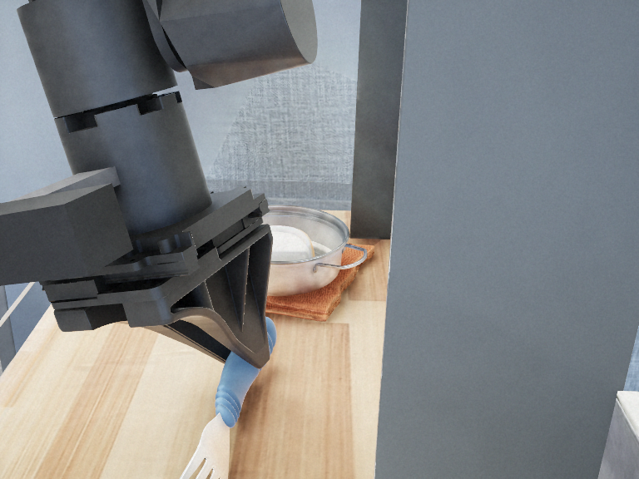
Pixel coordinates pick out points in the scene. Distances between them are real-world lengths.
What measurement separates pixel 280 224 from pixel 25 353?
0.684 ft

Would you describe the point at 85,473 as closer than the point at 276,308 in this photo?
Yes

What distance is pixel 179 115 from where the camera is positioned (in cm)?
33.2

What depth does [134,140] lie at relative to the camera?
316mm

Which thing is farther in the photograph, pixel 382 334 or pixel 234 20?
pixel 382 334

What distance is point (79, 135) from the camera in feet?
1.04

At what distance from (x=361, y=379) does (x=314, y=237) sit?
0.531ft

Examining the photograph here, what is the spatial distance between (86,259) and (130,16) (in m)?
0.12

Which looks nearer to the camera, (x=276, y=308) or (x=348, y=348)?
(x=348, y=348)

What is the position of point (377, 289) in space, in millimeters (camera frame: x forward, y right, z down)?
(531, 41, 36)

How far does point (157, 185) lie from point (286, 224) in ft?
0.83

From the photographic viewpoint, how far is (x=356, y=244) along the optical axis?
1.907 feet

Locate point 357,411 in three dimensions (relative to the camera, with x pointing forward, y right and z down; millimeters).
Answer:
(405, 20, 93)

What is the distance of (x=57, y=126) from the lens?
32.7cm

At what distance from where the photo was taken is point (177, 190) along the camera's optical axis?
328 mm

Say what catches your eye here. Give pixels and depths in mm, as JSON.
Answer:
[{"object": "fork", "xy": [213, 445], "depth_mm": 349}]

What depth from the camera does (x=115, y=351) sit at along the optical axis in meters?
0.45

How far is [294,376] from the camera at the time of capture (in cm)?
43.3
